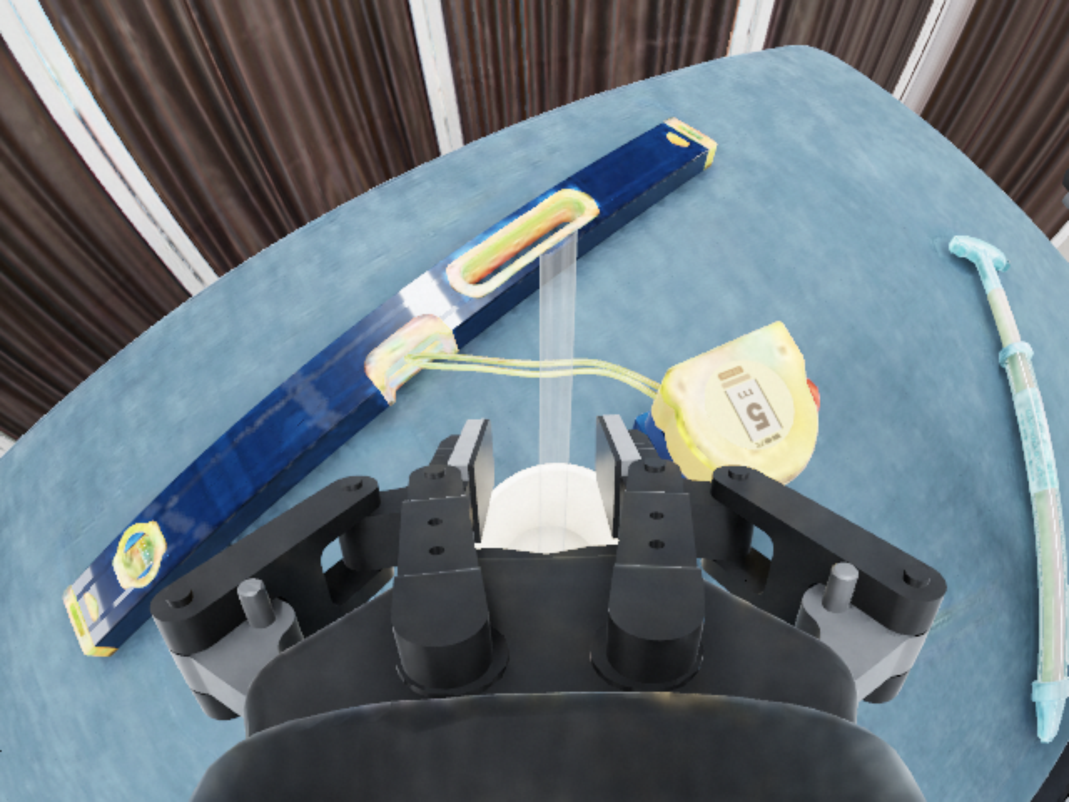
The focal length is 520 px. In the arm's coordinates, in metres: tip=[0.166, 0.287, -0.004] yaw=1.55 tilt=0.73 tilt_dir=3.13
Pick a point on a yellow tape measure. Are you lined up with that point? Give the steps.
Yellow tape measure: pixel (759, 400)
Spot straight below the gripper: (545, 486)
Error right in the picture ≈ 0.087 m
Error up in the picture ≈ 0.032 m
Picture right, in the arm's axes = (cos(yaw), sin(yaw)) = (cos(1.55), sin(1.55)) = (0.021, 1.000)
Picture up, in the arm's axes = (-sin(yaw), cos(yaw)) = (-1.000, 0.021)
Move = error right * picture right + error up * picture up = 0.087 * (0.021, 1.000) + 0.032 * (-1.000, 0.021) = (-0.030, 0.088) m
Goal = tip + move = (0.166, 0.287) + (-0.030, 0.088) = (0.136, 0.375) m
Length of the move = sqrt((-0.030)^2 + 0.088^2) = 0.093 m
Lined up (within 0.02 m)? 0.093 >= 0.02, so no
